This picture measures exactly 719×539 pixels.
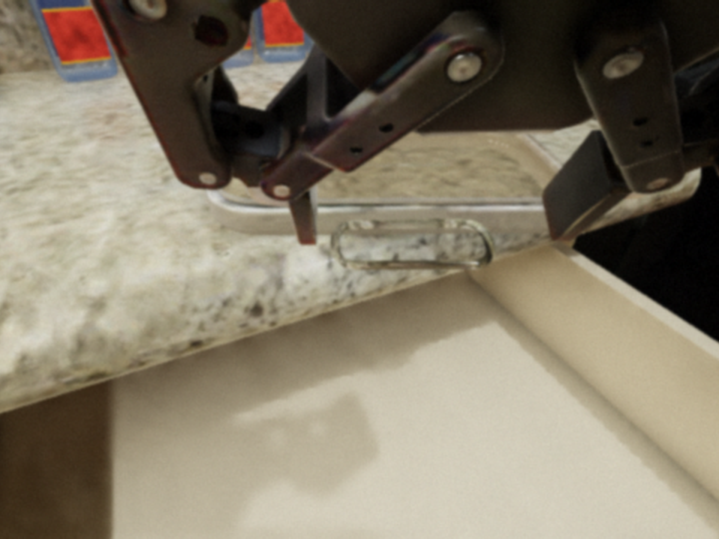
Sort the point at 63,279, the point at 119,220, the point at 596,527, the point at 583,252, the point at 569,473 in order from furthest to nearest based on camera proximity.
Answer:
1. the point at 583,252
2. the point at 569,473
3. the point at 596,527
4. the point at 119,220
5. the point at 63,279

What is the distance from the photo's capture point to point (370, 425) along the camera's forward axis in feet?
0.862

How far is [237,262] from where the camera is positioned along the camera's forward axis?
0.568ft

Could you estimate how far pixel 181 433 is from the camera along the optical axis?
25.1 centimetres

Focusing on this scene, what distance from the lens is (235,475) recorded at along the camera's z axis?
0.765 feet

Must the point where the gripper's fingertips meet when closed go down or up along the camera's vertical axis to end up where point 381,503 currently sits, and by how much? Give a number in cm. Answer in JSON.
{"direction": "down", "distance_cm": 14.4}

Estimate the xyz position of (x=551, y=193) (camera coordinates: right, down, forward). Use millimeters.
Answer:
(70, -28, 154)

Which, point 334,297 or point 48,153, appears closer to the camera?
point 334,297

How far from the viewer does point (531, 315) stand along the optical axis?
0.331 meters

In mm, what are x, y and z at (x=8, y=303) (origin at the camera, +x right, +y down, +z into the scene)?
(-135, 13, 148)

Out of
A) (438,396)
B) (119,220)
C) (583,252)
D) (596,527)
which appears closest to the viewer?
(119,220)

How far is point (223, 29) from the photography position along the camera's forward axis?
0.062m

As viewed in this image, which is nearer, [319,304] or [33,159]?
[319,304]

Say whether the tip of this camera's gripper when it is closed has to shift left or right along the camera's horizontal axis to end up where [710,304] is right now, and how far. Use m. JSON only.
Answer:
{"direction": "right", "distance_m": 1.042}

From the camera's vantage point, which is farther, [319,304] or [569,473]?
[569,473]

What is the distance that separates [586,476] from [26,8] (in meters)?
0.657

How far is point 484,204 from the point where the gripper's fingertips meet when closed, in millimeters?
38

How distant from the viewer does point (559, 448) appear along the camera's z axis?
0.258 meters

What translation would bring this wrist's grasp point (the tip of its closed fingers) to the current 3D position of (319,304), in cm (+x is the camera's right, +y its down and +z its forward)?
(-4.5, 3.0, 1.6)

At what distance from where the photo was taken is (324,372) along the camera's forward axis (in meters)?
0.294

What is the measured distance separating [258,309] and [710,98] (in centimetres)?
15.9

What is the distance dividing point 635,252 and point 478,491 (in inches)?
51.99

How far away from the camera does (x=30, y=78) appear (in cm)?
42.1

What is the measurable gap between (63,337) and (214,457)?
134mm

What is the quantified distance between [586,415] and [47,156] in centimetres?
39.7

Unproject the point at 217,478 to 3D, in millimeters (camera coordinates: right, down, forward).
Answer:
(-83, 122, 231)

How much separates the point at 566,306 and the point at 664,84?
0.250m
